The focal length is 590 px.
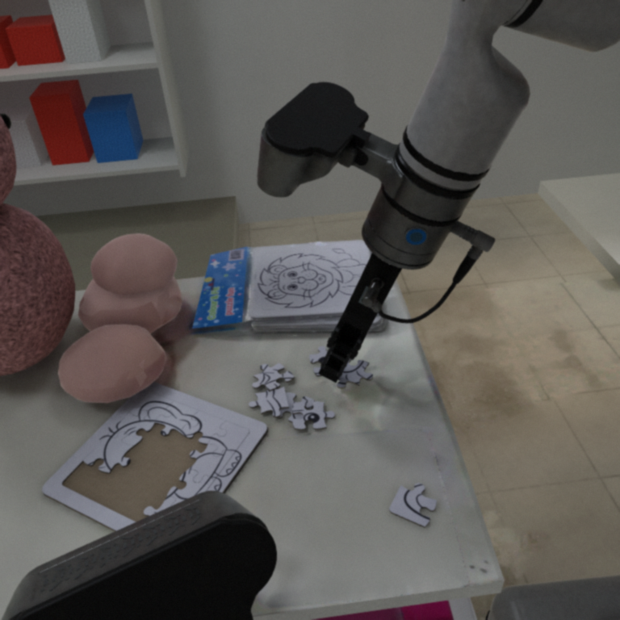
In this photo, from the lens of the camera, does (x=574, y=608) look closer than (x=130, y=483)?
No

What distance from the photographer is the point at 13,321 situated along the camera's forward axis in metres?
0.50

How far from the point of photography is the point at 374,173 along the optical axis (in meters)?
0.38

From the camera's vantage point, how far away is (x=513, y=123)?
33.4 cm

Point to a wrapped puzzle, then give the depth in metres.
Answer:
(278, 271), 0.673 metres

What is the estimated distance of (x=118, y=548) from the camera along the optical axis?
0.718ft

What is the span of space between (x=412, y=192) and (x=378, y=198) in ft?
0.12

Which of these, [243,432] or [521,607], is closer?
[243,432]

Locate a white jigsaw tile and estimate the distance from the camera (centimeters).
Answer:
(357, 375), 52.2 centimeters

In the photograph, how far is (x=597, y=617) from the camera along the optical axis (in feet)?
3.33

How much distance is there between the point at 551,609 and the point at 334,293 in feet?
2.55

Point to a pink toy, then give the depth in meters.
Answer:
(129,278), 0.570 meters

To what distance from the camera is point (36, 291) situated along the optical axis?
51.0 cm

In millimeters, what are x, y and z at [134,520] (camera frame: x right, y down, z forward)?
(-132, 158, 445)

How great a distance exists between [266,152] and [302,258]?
34.1cm

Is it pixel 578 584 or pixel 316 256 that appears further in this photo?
pixel 578 584

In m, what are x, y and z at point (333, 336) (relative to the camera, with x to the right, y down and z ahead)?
(0.018, 0.020, 0.452)

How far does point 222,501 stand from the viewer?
232 millimetres

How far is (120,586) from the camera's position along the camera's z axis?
0.656 ft

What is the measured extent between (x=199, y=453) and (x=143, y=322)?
156mm
